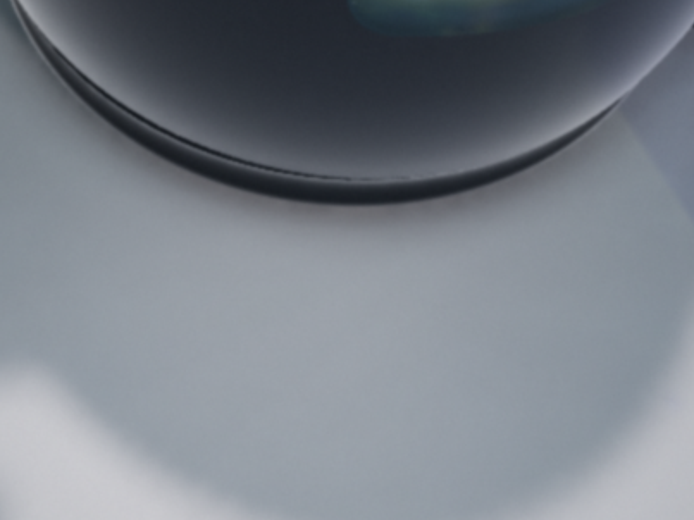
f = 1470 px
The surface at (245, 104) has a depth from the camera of 24 cm.
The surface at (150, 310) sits 27 cm from the camera.
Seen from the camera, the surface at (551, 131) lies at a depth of 26 cm.
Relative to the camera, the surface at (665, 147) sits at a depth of 29 cm.
